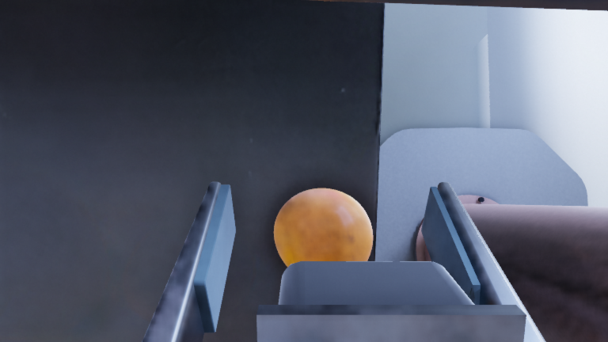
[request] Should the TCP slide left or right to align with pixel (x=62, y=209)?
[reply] Left
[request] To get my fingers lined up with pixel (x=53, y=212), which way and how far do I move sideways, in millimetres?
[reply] Left 135 millimetres
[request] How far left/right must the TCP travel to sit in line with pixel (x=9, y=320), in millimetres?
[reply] Left 155 millimetres
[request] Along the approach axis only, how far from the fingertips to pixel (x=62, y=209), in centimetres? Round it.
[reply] About 5 centimetres
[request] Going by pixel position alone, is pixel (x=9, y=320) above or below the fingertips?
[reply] Below
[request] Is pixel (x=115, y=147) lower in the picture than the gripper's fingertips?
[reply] Nope
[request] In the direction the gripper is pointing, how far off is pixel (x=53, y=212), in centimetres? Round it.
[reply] About 5 centimetres
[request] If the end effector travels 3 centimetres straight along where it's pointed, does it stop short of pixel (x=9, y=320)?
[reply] Nope
